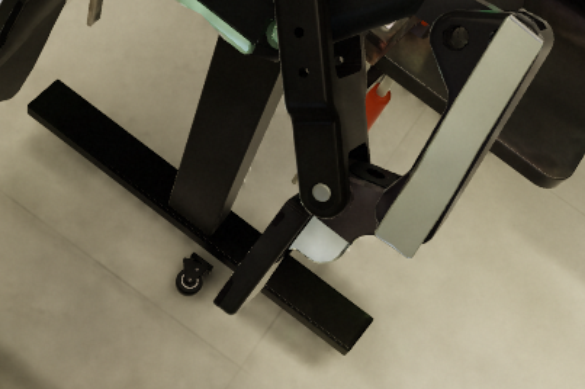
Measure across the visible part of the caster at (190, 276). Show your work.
True span ≈ 6.6 cm
Endpoints: (180, 294), (201, 257)
Apparent span = √((201 - 180)² + (294 - 257)²) = 43 px
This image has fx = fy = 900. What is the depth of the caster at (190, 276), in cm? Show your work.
Distance = focal length · true span / apparent span = 900 · 6.6 / 43 = 138.1 cm
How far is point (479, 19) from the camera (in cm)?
19.3
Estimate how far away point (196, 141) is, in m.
1.156
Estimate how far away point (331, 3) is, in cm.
20.6
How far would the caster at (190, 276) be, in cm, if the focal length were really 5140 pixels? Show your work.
Distance = focal length · true span / apparent span = 5140 · 6.6 / 43 = 788.9 cm
